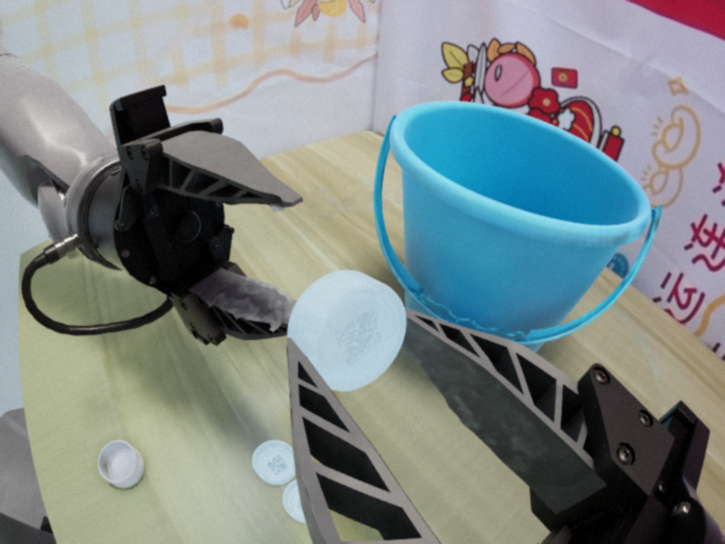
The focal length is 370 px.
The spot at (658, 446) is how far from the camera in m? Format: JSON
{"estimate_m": 0.06}
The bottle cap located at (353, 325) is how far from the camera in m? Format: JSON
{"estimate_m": 0.09}
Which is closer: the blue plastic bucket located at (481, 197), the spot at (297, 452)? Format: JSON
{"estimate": "spot at (297, 452)"}
